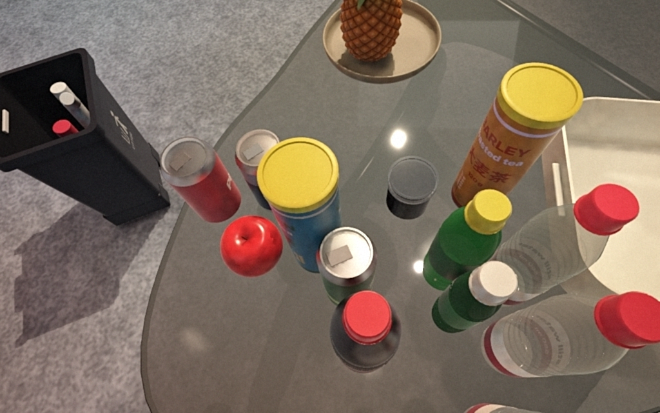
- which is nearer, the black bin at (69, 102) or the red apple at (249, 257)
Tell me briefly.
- The red apple is in front.
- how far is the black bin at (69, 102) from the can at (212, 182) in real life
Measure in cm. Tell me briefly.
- Roughly 49.5 cm.
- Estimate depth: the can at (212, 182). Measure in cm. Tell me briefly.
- Maybe 42.2 cm.
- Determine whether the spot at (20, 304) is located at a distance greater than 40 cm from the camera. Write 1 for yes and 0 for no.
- 1
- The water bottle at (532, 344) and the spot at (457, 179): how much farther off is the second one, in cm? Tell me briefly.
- I'd say 17.9 cm.
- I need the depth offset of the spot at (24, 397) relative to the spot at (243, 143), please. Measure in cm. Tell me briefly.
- The spot at (24, 397) sits 35.5 cm further back.
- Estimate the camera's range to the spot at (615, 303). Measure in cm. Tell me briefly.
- I'd say 21.7 cm.
